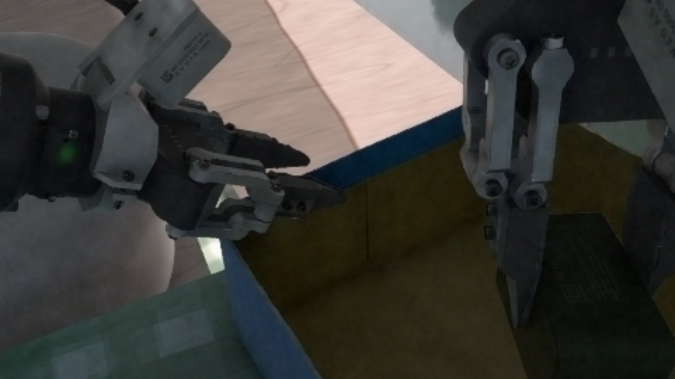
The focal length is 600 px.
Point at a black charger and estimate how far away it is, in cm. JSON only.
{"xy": [609, 351], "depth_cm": 18.9}
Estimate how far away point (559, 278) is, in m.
0.210
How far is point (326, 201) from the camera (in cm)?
34.3
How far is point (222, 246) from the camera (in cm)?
35.1
